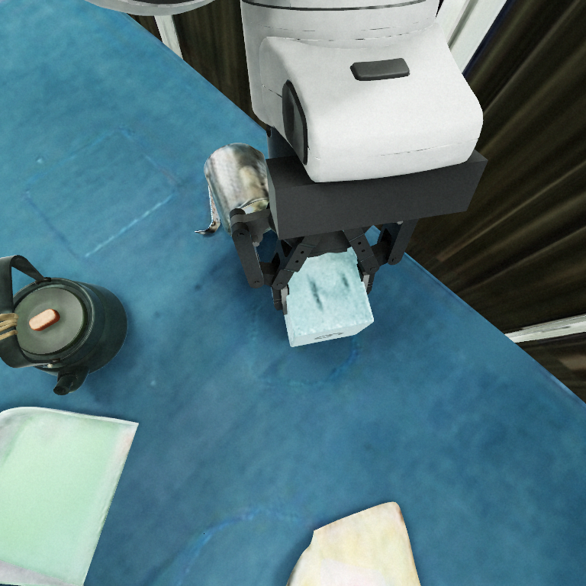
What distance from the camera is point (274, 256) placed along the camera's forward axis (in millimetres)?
268

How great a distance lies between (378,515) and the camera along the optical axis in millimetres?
311

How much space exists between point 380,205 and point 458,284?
734 mm

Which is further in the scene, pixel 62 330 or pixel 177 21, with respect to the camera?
pixel 177 21

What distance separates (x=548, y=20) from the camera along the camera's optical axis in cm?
32.3

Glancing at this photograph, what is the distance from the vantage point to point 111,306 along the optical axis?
0.319m

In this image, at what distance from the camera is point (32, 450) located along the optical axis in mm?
312

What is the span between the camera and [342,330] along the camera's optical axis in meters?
0.283

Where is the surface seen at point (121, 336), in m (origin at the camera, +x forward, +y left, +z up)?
(0.329, 0.170, -0.044)

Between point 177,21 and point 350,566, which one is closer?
point 350,566

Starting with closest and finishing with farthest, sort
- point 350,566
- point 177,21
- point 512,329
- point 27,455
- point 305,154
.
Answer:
point 305,154
point 350,566
point 27,455
point 177,21
point 512,329

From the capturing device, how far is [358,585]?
27.2cm

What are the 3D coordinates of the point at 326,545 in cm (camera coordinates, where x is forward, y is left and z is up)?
(29.5, -3.0, -22.5)

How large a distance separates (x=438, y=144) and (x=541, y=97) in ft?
1.281

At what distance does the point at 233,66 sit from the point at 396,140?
0.680 meters

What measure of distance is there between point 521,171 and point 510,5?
20.6 centimetres

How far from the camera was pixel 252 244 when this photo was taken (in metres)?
0.229
